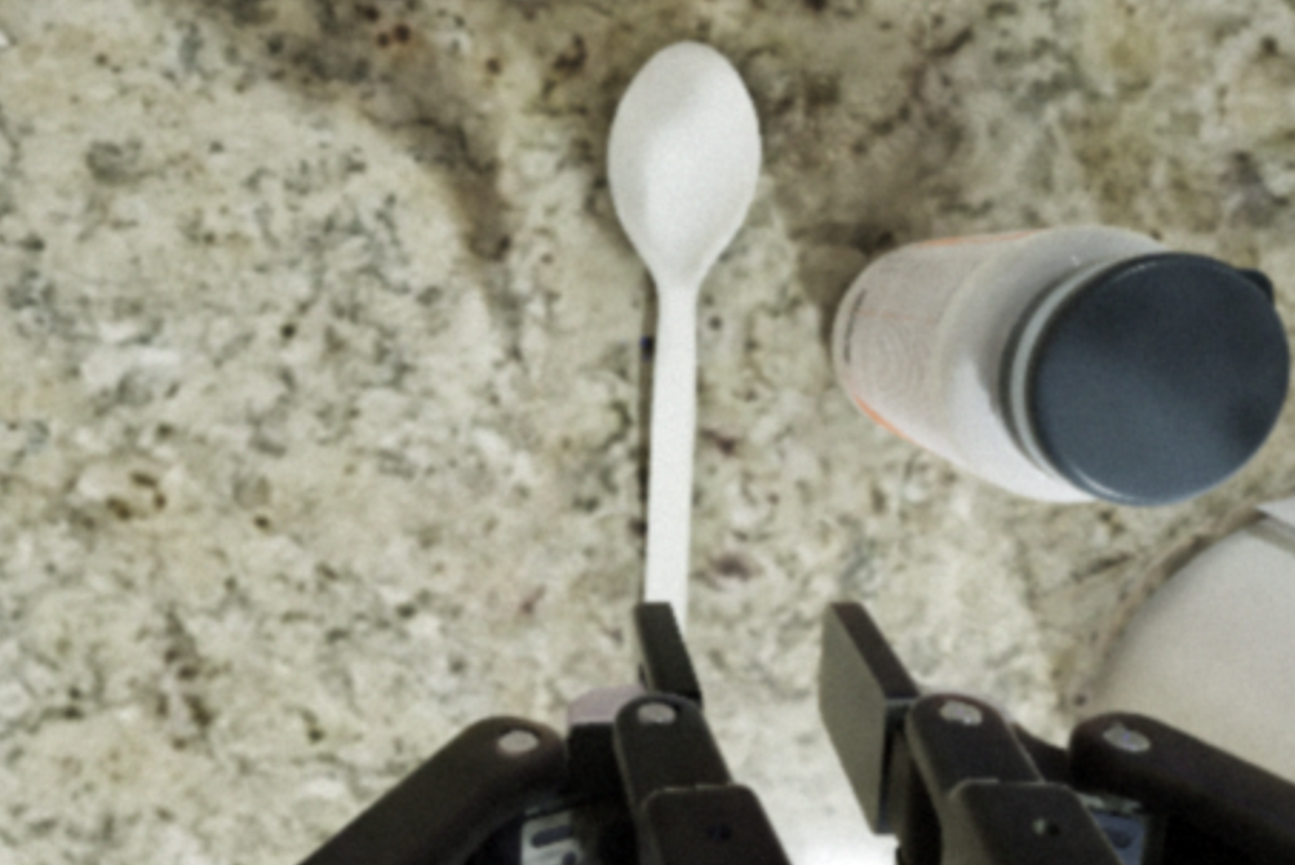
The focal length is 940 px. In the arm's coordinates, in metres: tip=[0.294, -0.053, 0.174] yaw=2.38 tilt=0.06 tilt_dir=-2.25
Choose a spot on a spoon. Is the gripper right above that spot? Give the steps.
Spoon: pixel (683, 115)
Going straight down, the gripper lands at: (689, 526)
Error right in the image ≈ -0.003 m
Error up in the image ≈ 0.105 m
Image right, in the arm's axes = (cos(yaw), sin(yaw)) = (cos(2.38), sin(2.38)) = (-0.724, 0.690)
Image up, in the arm's axes = (-sin(yaw), cos(yaw)) = (-0.690, -0.724)
Move = error right × image right + error up × image up = -0.003 × (-0.724, 0.690) + 0.105 × (-0.690, -0.724) = (-0.070, -0.078) m
New position = tip + move = (0.294, -0.053) + (-0.070, -0.078) = (0.224, -0.131) m
Distance to move = √((-0.070)² + (-0.078)²) = 0.105 m
Lined up (within 0.02 m)? 0.105 ≥ 0.02, so no
